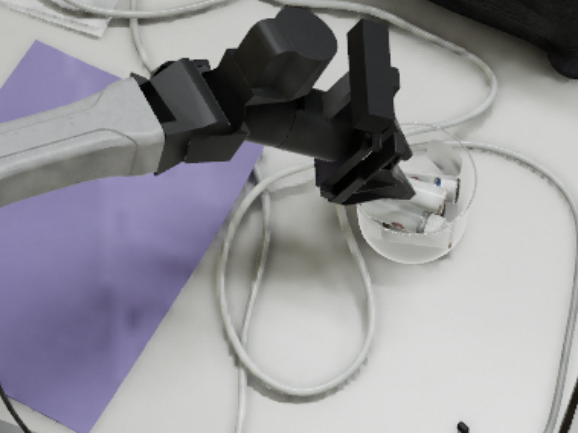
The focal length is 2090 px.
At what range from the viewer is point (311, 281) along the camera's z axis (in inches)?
74.22

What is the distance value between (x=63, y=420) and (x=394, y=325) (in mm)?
304

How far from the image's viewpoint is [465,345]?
6.066 ft

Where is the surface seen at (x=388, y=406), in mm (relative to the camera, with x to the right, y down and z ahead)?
(87, 167, 1826)

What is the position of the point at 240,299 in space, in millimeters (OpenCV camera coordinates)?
(-44, 75, 1880)

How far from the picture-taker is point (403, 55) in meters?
1.989

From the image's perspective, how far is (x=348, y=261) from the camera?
6.209 feet

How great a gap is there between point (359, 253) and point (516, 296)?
0.483ft

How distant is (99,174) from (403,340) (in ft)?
1.154

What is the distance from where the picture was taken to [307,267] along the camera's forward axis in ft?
6.206

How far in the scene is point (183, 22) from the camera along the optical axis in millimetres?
2018

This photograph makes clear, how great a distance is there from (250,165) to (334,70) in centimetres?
13.6

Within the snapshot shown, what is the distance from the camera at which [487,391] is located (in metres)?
1.828

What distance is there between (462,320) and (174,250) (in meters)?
0.270

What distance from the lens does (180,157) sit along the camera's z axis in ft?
5.513

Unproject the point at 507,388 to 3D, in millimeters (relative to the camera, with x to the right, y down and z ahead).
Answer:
(192, 151, 1828)

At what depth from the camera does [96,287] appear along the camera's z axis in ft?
6.202

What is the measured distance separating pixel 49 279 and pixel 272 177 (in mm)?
221
